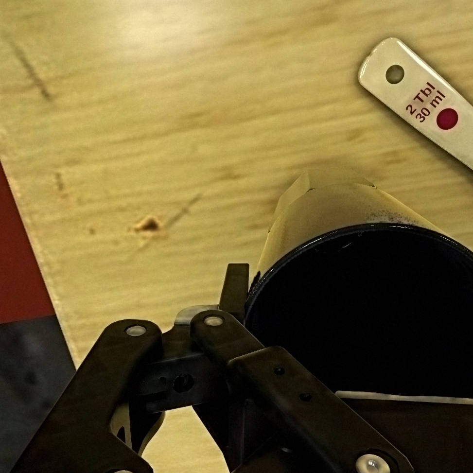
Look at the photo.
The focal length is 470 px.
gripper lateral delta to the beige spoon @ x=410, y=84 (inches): right 1.6
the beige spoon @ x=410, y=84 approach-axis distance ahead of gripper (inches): 4.0
